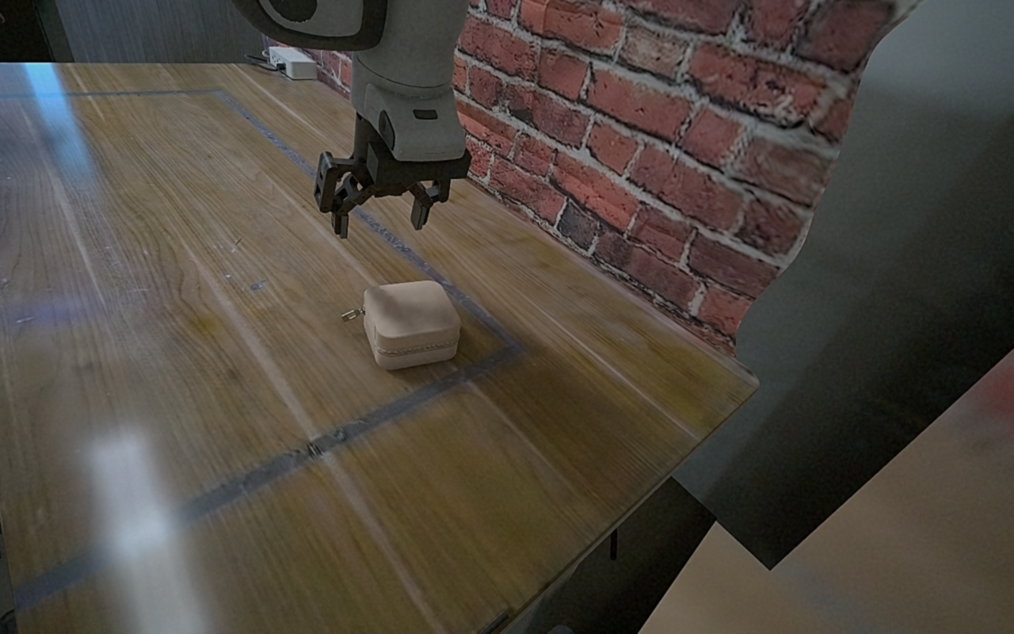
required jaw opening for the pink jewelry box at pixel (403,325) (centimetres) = 11.0
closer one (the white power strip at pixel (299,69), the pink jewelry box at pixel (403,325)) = pink jewelry box
